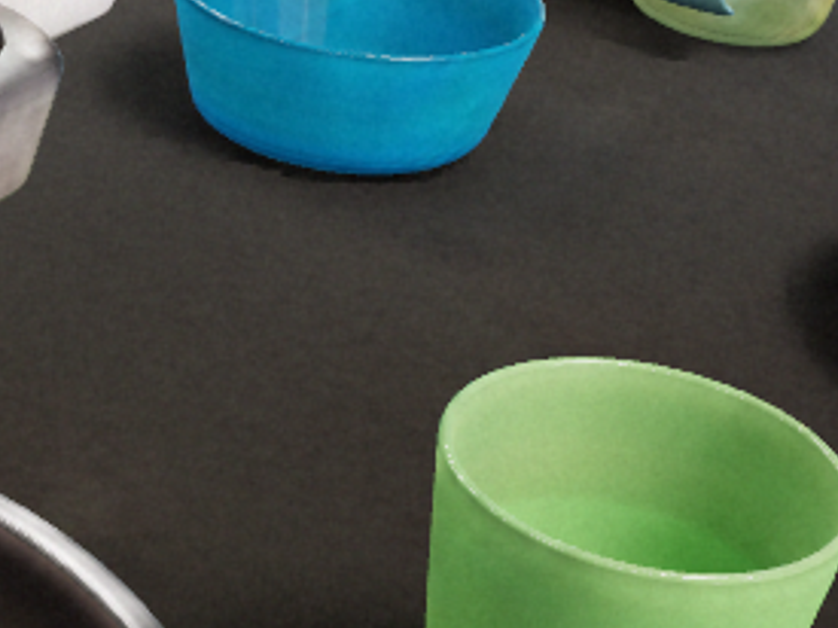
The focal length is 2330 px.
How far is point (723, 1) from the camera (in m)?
0.800
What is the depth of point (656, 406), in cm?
45.3
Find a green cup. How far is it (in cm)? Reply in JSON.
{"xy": [641, 522], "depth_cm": 46.4}
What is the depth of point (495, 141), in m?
0.747
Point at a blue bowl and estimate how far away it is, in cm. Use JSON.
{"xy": [284, 4], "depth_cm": 77.5}
